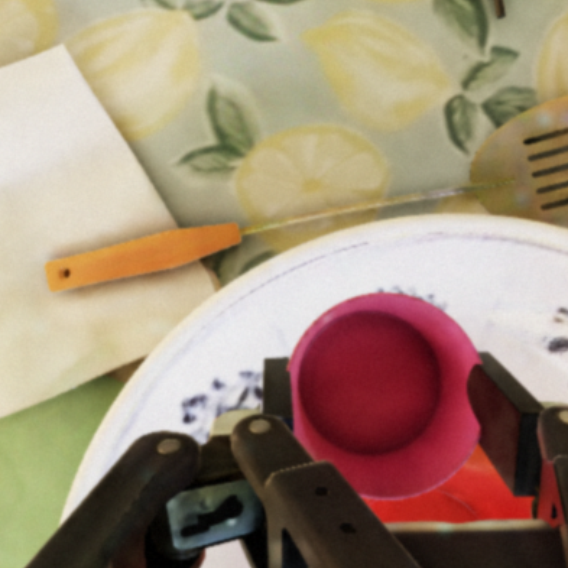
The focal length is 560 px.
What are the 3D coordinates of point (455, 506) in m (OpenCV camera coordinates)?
(0.086, 0.111, 0.287)

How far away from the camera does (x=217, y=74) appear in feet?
1.001

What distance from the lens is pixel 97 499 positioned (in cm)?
9.7

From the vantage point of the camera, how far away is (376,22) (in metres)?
0.307

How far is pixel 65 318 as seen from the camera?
0.292 m

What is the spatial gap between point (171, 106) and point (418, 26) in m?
0.144

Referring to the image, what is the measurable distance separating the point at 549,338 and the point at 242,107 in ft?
0.648

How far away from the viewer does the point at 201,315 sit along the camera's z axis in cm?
22.8

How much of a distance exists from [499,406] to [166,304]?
0.630 ft

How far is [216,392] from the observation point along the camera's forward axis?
0.265 m

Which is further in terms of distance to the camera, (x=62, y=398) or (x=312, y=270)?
(x=62, y=398)

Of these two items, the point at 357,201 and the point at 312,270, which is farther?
the point at 357,201

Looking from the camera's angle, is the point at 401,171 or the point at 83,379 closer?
the point at 83,379

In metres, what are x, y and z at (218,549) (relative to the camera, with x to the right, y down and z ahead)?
(-0.032, 0.129, 0.281)

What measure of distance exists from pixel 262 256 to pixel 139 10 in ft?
0.502

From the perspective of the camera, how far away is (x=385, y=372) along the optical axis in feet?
0.590

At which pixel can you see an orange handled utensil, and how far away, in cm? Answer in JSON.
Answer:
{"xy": [499, 182], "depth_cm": 30.1}

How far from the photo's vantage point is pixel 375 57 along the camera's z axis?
306 mm
